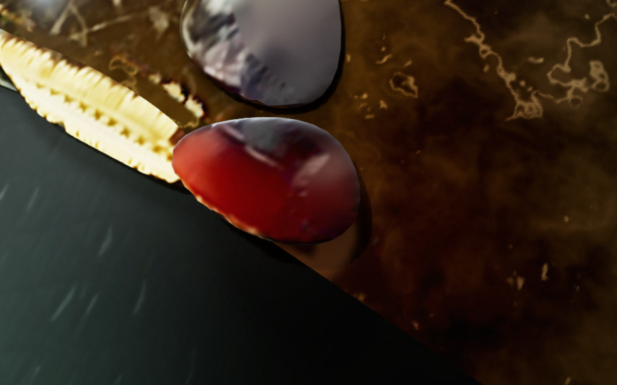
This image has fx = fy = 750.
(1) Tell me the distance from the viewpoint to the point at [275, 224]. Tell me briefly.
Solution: Depth: 0.567 m.
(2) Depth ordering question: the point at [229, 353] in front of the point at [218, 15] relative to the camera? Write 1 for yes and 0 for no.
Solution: 1
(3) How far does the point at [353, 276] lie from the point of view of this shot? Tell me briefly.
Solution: Approximately 0.633 m.
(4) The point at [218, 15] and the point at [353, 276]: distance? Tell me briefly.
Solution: 0.277 m or so.
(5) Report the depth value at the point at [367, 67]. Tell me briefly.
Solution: About 0.709 m from the camera.
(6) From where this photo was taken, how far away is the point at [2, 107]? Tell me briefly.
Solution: Around 0.689 m.
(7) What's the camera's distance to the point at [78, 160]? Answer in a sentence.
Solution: The point at [78, 160] sits about 0.668 m away.
